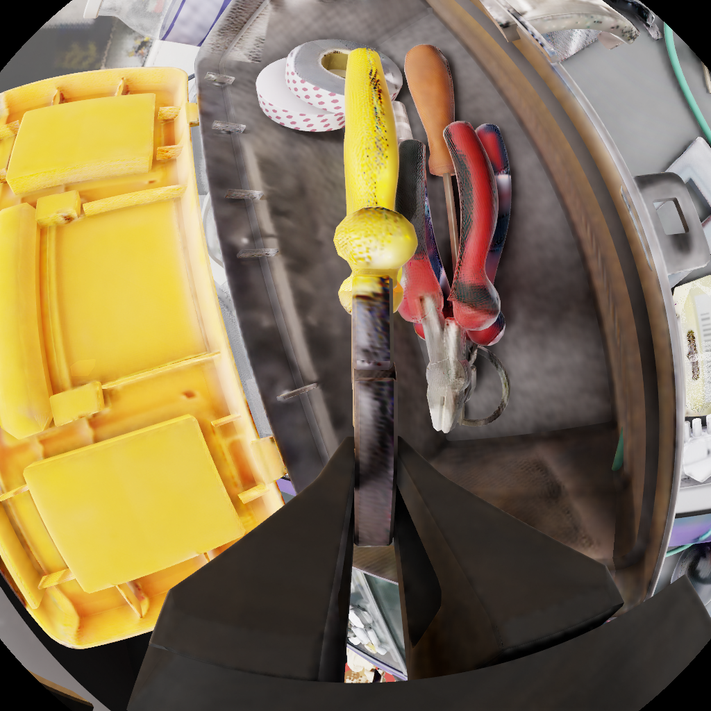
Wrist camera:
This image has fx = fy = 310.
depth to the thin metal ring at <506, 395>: 0.167 metres
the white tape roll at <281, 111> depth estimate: 0.149 metres
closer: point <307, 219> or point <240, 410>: Point <240, 410>
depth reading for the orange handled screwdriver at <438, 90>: 0.131 metres
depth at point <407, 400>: 0.192 metres
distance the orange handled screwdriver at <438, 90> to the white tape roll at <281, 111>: 0.095 metres
